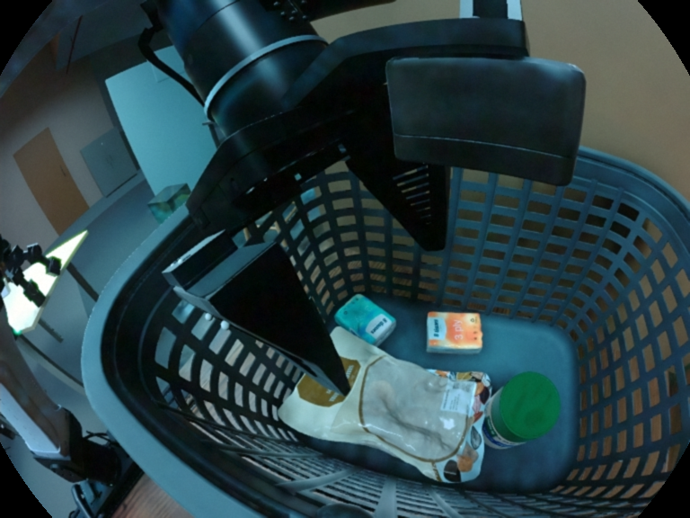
The orange tissue pack at (454, 334) further away than point (252, 471)? Yes or no?
Yes.

Next, the distance between the grey plastic basket at (207, 464) and the orange tissue pack at (454, 334). Measure in inches.
12.2 inches.

Q: distance between point (464, 512) and point (606, 255)? Measure in inches.
11.4 inches.

Which is farther out, the grey plastic basket at (207, 464) or point (606, 255)?
Point (606, 255).

what is distance of point (368, 460) to the camera
Measure in inches.
9.3 inches.

Work out how far point (464, 512) is from the camera's viewpoint. Measure in inches.
3.6 inches.

Would you say point (325, 32) or point (187, 37) is farther from the camera?
Point (325, 32).

Tell me how far it is between point (252, 471) and point (368, 460). Measure in inches.
8.9 inches.

